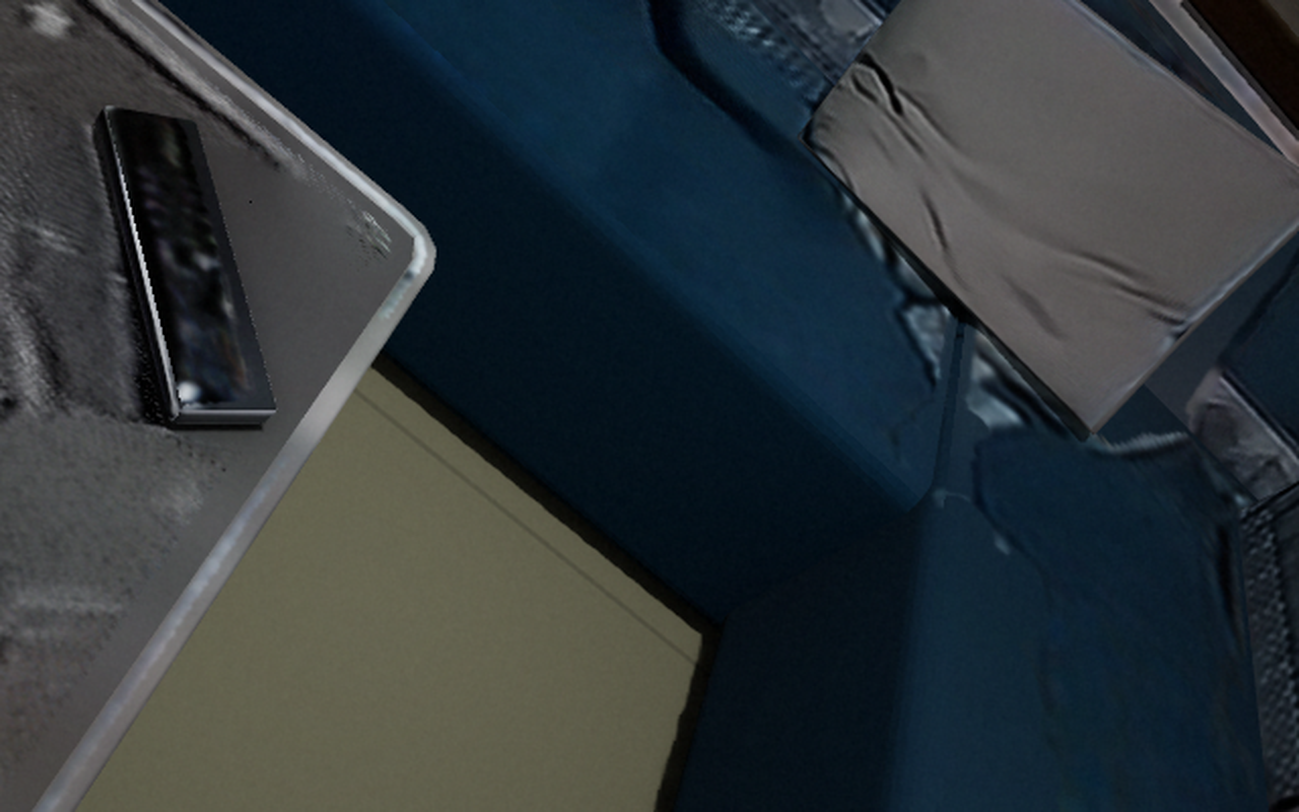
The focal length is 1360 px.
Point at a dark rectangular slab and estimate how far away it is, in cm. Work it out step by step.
Location: (208, 289)
Edges: (134, 277), (233, 252)
Size in the image = √((233 - 134)² + (277 - 252)²) = 102 px
Actual size ≈ 4.7 cm
Distance = focal length × actual size / size in the image = 1360 × 4.7 / 102 = 62.7 cm
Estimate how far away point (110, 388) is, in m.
0.554
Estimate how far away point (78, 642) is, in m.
0.494
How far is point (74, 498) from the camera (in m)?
0.520
